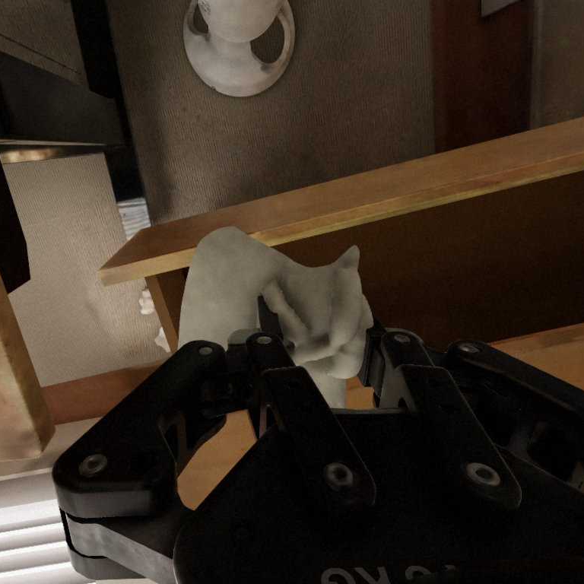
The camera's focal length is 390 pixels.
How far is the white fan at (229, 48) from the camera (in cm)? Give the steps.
True span ~ 24.4 cm
Opposite edges: (185, 48), (293, 48)
Apparent span = 293 - 185 = 108 px
Depth = focal length * true span / apparent span = 390 * 24.4 / 108 = 88.1 cm
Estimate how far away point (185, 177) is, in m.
1.022
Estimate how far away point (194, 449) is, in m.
0.110
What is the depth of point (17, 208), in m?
1.044
